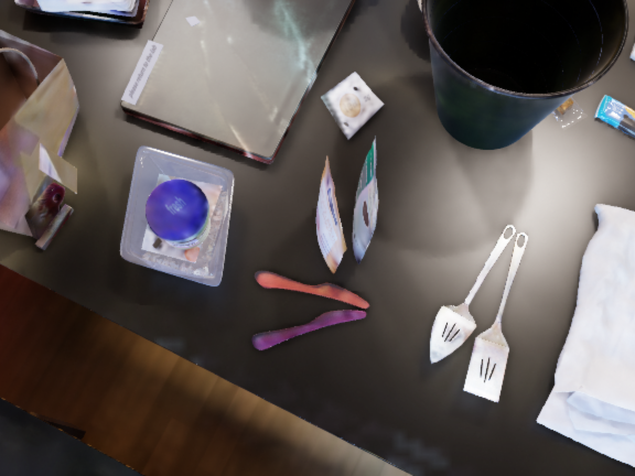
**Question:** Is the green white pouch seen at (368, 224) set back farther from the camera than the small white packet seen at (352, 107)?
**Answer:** no

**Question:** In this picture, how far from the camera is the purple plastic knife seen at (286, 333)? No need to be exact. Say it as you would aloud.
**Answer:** one hundred fourteen centimetres

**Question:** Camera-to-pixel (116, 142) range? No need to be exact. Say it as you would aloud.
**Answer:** one hundred twenty-five centimetres

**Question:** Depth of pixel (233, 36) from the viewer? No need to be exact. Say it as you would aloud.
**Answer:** one hundred twenty-nine centimetres

